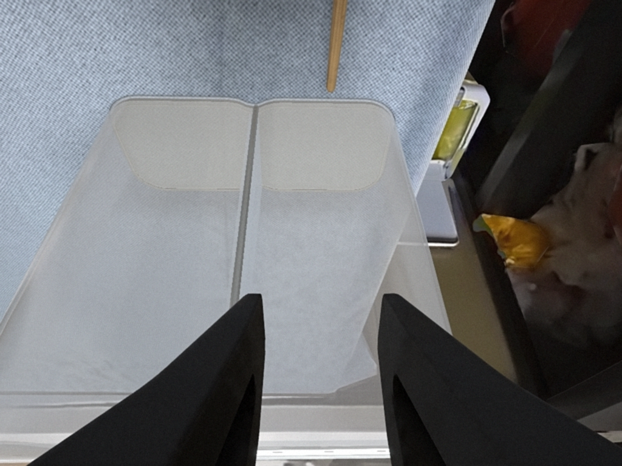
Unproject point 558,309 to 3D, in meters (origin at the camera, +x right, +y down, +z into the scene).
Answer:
(0.447, 0.139, 0.724)

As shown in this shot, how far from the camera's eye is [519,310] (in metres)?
0.678

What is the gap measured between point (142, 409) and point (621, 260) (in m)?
0.780

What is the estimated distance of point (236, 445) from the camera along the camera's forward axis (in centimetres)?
6.2

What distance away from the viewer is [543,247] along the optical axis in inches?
27.07

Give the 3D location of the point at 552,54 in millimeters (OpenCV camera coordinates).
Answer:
(577, -428, 958)

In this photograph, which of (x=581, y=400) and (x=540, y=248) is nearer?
(x=581, y=400)

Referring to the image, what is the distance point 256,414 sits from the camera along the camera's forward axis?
6.9 centimetres

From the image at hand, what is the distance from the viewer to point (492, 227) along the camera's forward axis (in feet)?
2.544

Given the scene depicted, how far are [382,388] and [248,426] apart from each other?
0.027m

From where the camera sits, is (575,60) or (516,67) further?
(516,67)

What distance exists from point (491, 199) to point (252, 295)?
802mm

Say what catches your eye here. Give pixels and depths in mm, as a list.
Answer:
- orange plastic bag (517, 246): 724 mm
- dark red-orange bag (520, 25): 808 mm
- tan wooden chopstick (339, 14): 160 mm

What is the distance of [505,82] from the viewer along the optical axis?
1.017 meters

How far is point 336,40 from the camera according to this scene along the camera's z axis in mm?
169

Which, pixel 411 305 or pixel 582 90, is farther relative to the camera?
pixel 582 90

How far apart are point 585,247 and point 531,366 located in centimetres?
21.5

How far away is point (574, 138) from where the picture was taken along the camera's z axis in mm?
660
